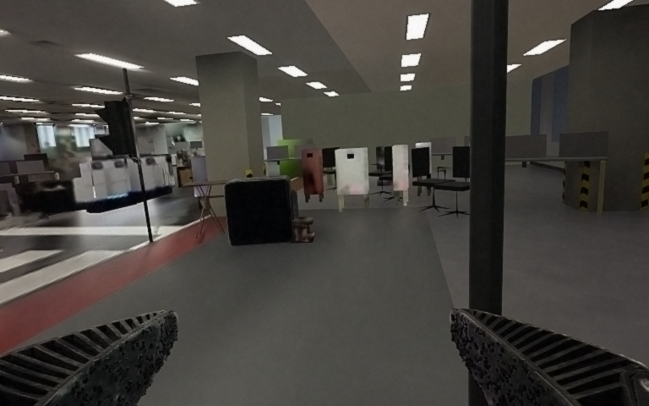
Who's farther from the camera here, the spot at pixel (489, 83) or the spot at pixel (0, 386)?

the spot at pixel (489, 83)

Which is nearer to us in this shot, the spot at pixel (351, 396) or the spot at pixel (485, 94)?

the spot at pixel (485, 94)

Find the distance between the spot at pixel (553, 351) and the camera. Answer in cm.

9.8cm

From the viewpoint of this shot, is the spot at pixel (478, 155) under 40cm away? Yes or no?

yes

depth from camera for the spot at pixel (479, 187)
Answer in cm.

20.5cm

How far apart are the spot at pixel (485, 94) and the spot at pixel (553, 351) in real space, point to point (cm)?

13.7cm

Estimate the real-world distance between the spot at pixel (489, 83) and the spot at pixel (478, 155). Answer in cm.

3.7cm

